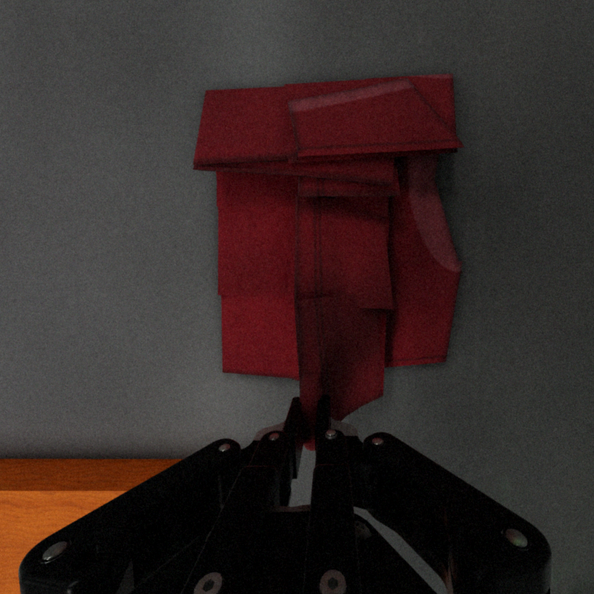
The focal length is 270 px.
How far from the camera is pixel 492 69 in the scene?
0.698 feet

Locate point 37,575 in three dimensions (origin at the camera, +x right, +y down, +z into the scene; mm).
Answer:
(-58, 64, 73)

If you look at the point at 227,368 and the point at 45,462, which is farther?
the point at 45,462

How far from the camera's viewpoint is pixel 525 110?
21.2 cm

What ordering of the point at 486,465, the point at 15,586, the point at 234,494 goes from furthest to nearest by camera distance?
the point at 15,586, the point at 486,465, the point at 234,494

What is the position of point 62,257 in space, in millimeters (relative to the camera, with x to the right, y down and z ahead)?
(-214, -38, 285)

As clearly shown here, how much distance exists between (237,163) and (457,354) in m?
0.254

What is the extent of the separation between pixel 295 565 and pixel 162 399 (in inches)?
10.09

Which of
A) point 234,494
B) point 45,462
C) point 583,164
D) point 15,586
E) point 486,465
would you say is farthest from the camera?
point 15,586

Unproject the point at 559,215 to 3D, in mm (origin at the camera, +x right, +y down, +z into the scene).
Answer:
(242, -75, 217)

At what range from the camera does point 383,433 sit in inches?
4.26

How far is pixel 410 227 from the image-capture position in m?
0.232

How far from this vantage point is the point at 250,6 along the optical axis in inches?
9.30

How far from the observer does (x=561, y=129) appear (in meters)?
0.210

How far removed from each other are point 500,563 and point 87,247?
0.342 metres

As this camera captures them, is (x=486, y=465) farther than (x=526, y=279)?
Yes

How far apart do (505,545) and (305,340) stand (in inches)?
4.77

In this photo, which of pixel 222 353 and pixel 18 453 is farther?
pixel 18 453

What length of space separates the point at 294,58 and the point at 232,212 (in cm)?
14.6

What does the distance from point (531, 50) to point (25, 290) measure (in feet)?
1.674

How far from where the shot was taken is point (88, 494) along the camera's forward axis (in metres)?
0.261

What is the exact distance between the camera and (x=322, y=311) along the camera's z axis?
0.585ft

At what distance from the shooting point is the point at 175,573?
7.0cm
